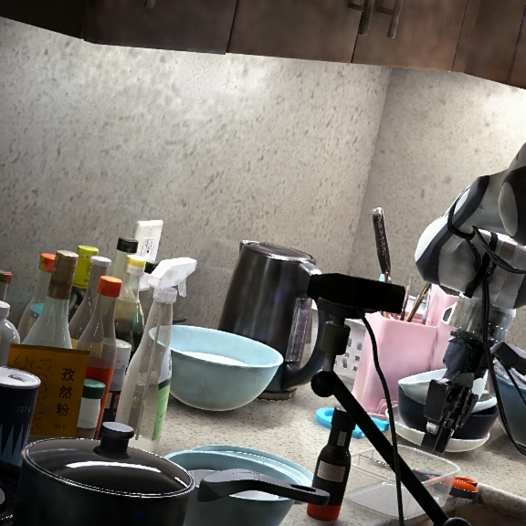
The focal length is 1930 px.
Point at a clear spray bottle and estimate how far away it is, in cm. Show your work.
Location: (149, 389)
Edge pixels: (126, 371), (170, 379)
Size in the image = √((170 - 126)² + (379 - 371)²) = 45 px
Real size ≈ 6.3 cm
Distance = focal length × real size / size in the image = 1930 × 6.3 / 45 = 270.2 cm
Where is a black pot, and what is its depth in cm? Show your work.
Location: (90, 460)
Edge pixels: (25, 445), (188, 472)
Size in the image = √((188 - 25)² + (472 - 445)²) = 165 px
Real size ≈ 18.4 cm
Distance = focal length × real size / size in the image = 1930 × 18.4 / 165 = 215.2 cm
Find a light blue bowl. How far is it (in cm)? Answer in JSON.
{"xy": [211, 388], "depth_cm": 298.5}
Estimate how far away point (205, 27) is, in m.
2.520
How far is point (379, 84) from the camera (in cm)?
366.5
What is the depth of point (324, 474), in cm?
260.3
